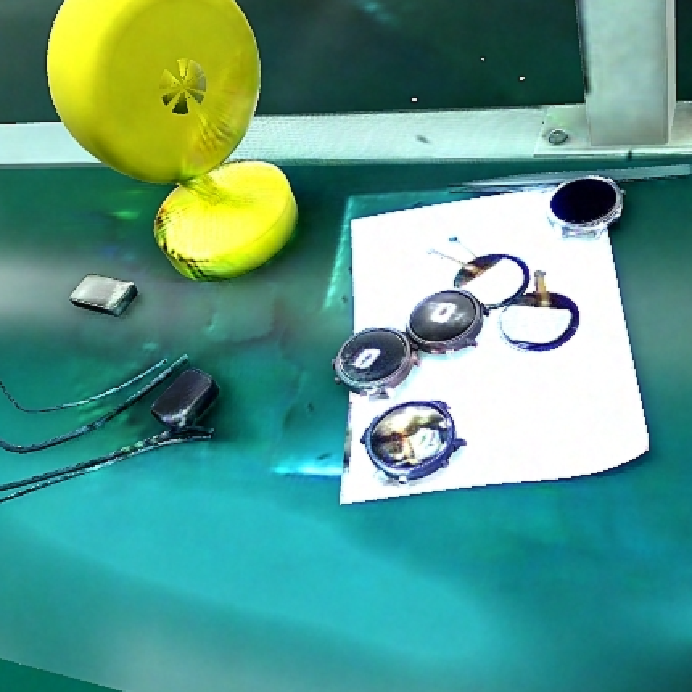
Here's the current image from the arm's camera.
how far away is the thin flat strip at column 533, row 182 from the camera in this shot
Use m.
0.54 metres
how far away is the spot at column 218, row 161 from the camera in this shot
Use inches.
21 inches
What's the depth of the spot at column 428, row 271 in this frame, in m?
0.52 metres
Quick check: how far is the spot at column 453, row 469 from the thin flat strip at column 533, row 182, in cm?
21 centimetres
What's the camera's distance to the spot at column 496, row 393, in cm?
45 centimetres
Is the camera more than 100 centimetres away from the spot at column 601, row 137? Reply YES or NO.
NO
